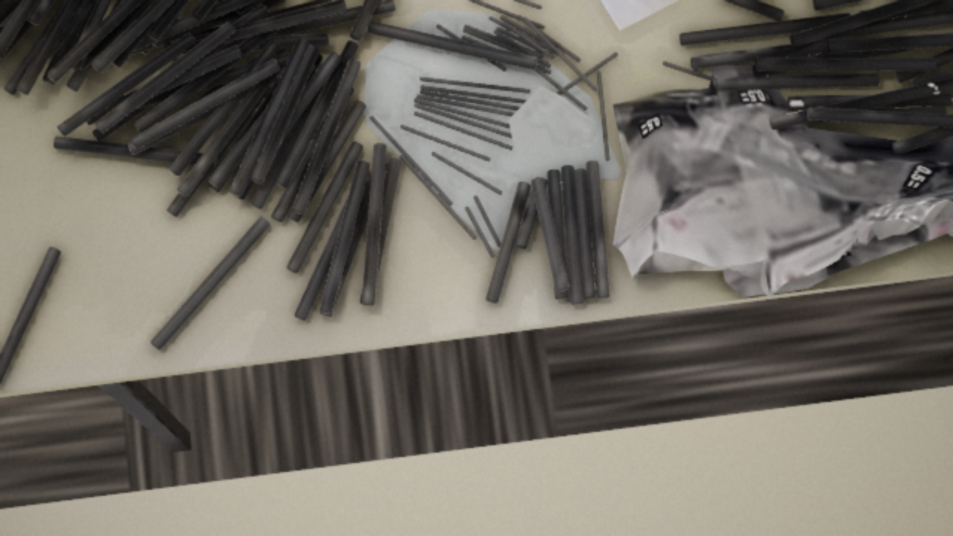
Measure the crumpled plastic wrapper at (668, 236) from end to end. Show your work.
True span ~ 8.8 cm
Endpoints: (616, 247), (722, 226)
Span in the image = sqrt((722 - 616)**2 + (247 - 226)**2) = 108 px
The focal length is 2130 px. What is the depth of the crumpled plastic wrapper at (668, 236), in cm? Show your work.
Depth = focal length * true span / span in the image = 2130 * 8.8 / 108 = 173.6 cm
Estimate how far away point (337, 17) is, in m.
1.80
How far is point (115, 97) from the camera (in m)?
1.75
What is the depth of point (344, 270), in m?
1.76
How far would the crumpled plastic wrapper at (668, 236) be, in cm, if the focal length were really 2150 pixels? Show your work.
Depth = focal length * true span / span in the image = 2150 * 8.8 / 108 = 175.2 cm
